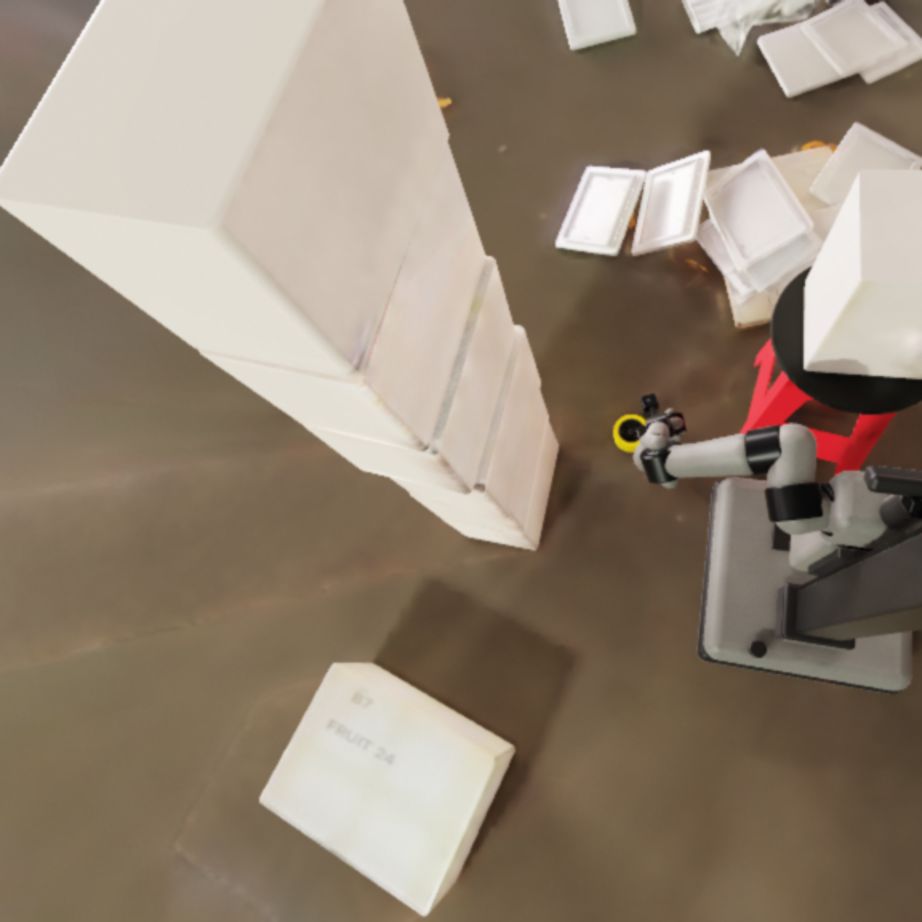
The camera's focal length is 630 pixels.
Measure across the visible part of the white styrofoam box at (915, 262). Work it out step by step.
True size ≈ 41.0 cm
Endpoints: (913, 377), (917, 170)
Apparent size = √((917 - 913)² + (377 - 170)²) = 207 px
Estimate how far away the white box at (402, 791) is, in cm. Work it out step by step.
True size ≈ 52.3 cm
Endpoints: (296, 729), (476, 835)
Apparent size = √((476 - 296)² + (835 - 729)²) = 209 px
Depth = focal length · true size / apparent size = 630 · 52.3 / 209 = 157.7 cm
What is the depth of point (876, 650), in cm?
148.2
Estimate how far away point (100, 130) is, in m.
0.501
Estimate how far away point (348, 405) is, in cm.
77.5
